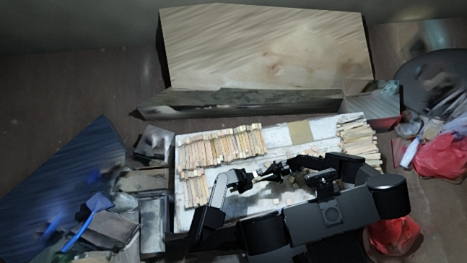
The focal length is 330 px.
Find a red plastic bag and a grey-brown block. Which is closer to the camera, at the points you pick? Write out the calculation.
Red plastic bag: at (449, 151), depth ≈ 197.7 cm
Grey-brown block: at (122, 225), depth ≈ 171.1 cm
Depths: 171.1 < 197.7
Closer to the camera: grey-brown block
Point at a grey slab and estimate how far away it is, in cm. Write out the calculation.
Pixel: (149, 214)
Edges: (153, 200), (153, 252)
Size in pixels = 252 − 200 = 52 px
Actual size ≈ 28.7 cm
Distance from the camera = focal length × actual size ÷ size in pixels = 330 × 28.7 ÷ 52 = 182.1 cm
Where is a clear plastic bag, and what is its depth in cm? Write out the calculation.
Pixel: (403, 128)
Edges: (400, 136), (415, 112)
Size in pixels = √((415 − 400)² + (136 − 112)²) = 28 px
Actual size ≈ 18.3 cm
Distance from the camera = focal length × actual size ÷ size in pixels = 330 × 18.3 ÷ 28 = 215.7 cm
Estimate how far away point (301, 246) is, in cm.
175.3
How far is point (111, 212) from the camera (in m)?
1.738
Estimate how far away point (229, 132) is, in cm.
177.2
